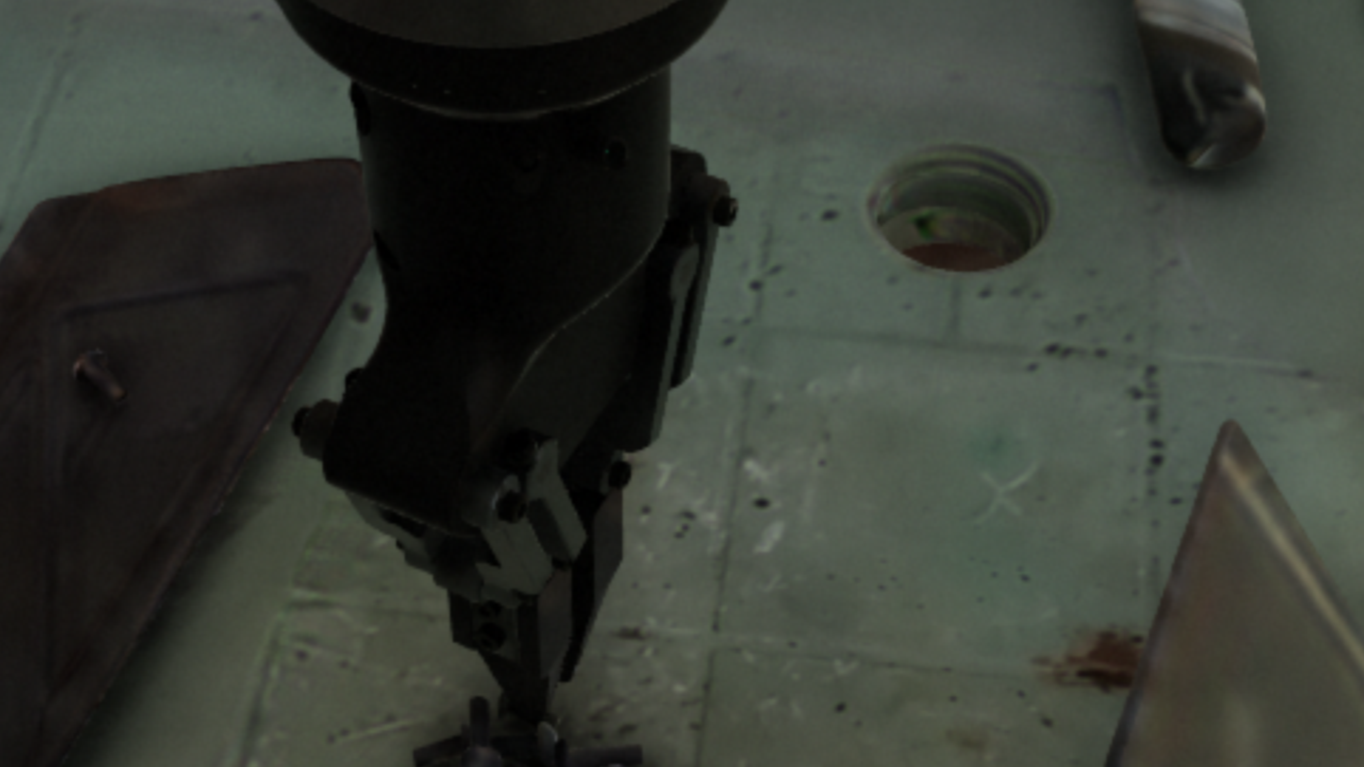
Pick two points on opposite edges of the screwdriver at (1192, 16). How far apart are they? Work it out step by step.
Real span ≈ 2.7 cm
Opposite edges: (1134, 32), (1242, 3)
Apparent span = sqrt((1242 - 1134)^2 + (32 - 3)^2) = 112 px
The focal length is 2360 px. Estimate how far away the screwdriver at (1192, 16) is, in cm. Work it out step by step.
Distance from the camera = focal length * real span / apparent span = 2360 * 2.7 / 112 = 56.9 cm
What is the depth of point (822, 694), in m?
0.506
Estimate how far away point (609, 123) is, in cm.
34.6
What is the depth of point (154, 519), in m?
0.532
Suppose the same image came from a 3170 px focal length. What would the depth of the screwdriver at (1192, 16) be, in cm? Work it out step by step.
Distance from the camera = focal length * real span / apparent span = 3170 * 2.7 / 112 = 76.4 cm
